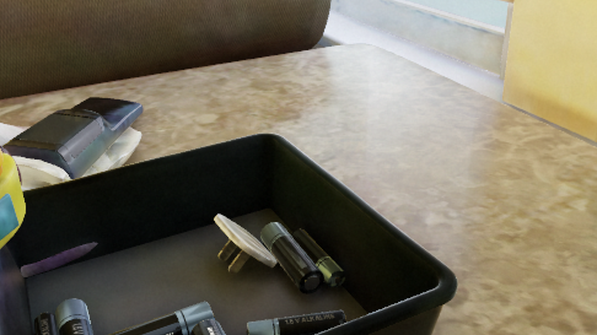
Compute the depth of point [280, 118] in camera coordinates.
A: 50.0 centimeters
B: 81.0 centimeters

A: 50.0 centimeters

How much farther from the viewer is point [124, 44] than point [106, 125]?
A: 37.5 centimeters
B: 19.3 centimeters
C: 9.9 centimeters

B: 19.3 centimeters

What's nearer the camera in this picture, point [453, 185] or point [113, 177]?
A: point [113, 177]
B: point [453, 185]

A: point [113, 177]

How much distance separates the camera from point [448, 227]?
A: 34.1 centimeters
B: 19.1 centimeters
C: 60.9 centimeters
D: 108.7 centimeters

A: 34.1 centimeters

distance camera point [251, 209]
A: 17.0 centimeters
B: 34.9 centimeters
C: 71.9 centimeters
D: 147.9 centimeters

B: 34.9 centimeters

